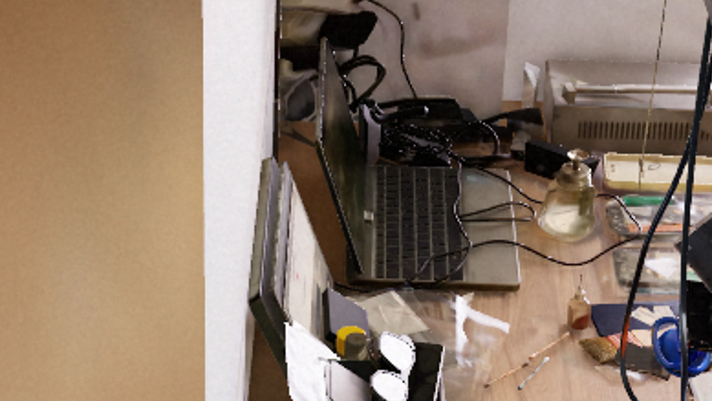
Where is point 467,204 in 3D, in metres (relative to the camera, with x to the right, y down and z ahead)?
(0.141, 0.005, 2.511)

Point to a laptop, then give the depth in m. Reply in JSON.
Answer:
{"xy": [394, 204], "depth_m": 2.503}

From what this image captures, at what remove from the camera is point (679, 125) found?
262.5 cm

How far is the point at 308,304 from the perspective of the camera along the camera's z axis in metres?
2.162

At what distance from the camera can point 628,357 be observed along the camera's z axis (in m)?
2.228

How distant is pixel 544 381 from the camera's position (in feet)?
7.222

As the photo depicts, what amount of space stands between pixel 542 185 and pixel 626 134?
0.474ft

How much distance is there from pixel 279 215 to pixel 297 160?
1.502 feet

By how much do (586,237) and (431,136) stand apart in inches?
11.26

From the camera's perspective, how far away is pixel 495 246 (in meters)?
2.425

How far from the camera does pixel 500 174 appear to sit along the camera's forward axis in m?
2.579

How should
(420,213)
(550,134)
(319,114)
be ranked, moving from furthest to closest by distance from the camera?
(550,134) > (420,213) > (319,114)

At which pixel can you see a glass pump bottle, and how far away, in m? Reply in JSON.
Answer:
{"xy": [579, 209], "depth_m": 2.449}

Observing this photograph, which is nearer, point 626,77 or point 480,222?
point 480,222

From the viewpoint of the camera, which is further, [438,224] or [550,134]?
[550,134]

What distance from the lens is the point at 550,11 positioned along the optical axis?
2722 mm

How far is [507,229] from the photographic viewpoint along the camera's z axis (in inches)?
96.83

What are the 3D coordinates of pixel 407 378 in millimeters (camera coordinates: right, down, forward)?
(52, 179, 2010)
